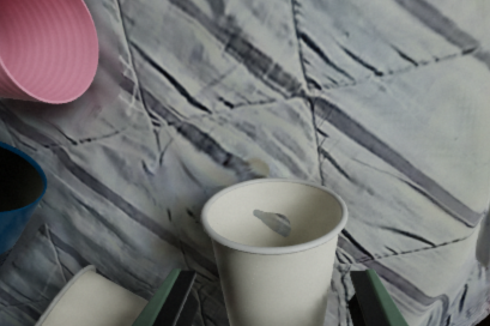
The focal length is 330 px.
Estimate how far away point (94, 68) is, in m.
0.19
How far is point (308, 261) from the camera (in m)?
0.14
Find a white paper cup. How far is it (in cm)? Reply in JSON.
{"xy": [277, 275], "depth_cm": 14.2}
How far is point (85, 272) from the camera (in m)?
0.21
